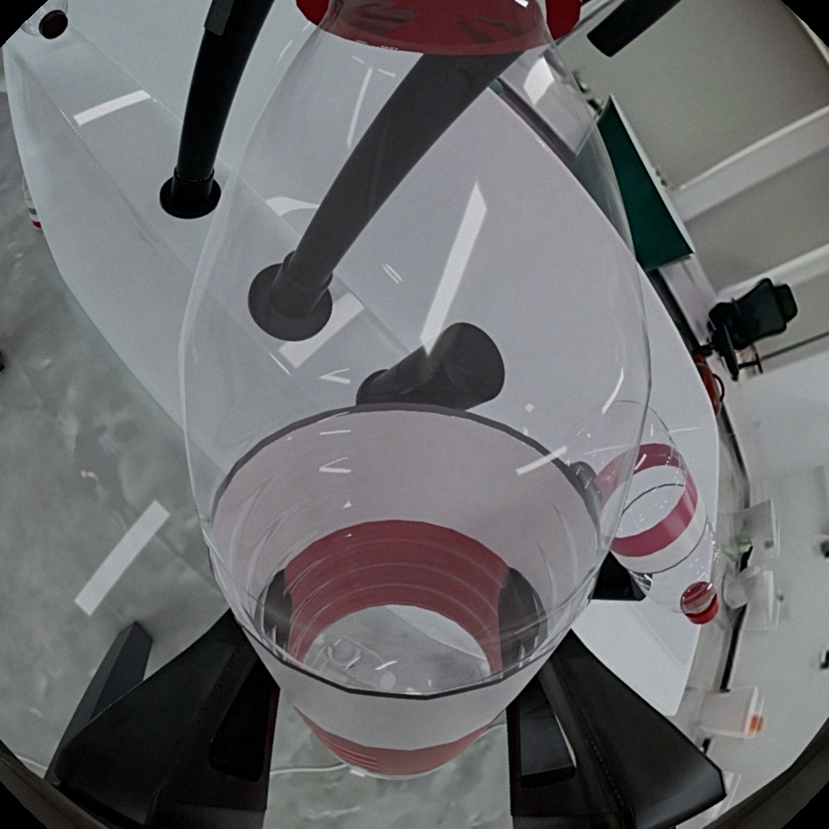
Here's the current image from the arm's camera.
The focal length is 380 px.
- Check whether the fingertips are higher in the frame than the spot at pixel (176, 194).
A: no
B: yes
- A
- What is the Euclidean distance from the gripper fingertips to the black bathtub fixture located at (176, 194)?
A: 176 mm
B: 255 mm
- B
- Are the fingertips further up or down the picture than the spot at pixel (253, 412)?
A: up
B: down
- B
